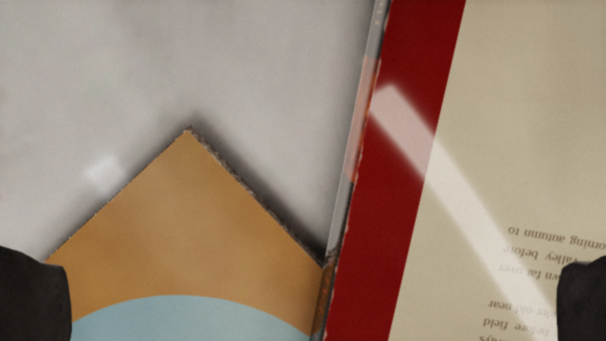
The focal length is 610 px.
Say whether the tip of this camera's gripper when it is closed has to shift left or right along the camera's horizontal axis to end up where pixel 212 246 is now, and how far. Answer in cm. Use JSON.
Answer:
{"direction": "left", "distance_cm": 2.1}

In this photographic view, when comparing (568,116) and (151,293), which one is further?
(151,293)

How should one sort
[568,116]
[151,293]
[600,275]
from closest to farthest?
[600,275], [568,116], [151,293]

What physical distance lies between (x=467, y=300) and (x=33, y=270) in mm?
83

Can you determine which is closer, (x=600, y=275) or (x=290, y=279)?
(x=600, y=275)

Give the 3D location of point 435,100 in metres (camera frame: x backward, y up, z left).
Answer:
(-0.115, 0.013, -0.025)

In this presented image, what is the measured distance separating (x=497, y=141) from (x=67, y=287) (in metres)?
0.080

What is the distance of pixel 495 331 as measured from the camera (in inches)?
4.94

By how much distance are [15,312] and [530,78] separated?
9.3 cm

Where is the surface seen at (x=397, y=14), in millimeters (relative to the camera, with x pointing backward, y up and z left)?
(-111, 28, -17)

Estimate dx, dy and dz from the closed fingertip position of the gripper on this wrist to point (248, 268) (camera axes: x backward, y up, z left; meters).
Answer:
(-0.047, -0.009, 0.013)

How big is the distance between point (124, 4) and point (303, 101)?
0.136 ft

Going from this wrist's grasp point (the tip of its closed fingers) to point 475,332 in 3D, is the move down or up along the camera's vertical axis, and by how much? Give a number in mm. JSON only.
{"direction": "down", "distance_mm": 21}

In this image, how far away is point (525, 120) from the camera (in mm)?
115

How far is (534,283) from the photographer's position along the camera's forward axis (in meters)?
0.123

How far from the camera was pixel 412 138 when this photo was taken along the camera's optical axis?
0.116 meters

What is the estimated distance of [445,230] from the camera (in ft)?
0.396

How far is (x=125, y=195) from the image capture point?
0.425 ft

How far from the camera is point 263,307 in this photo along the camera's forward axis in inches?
5.37

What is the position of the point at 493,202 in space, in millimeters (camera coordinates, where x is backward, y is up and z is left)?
(-119, -6, -37)

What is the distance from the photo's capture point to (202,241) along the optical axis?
13.2 centimetres

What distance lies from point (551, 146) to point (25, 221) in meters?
0.112

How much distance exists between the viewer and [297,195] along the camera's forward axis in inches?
5.33

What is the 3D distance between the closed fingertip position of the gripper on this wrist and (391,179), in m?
0.037

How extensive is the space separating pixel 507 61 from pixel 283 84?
0.045 metres

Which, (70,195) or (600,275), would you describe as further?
(70,195)

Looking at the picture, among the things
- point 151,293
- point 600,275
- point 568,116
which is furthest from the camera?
point 151,293
